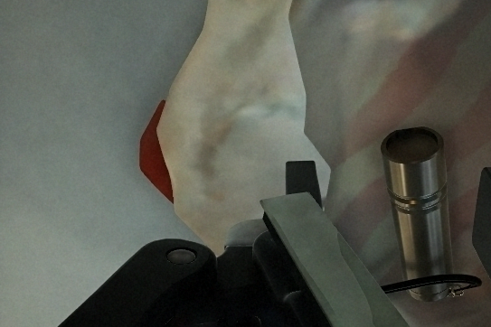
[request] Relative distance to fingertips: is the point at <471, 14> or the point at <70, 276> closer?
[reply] point at <471, 14>
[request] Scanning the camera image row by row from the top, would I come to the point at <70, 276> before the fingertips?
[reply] no
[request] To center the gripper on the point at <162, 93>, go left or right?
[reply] left
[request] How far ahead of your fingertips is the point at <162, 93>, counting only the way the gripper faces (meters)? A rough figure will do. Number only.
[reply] 0.14
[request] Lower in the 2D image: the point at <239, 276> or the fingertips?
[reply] the point at <239, 276>
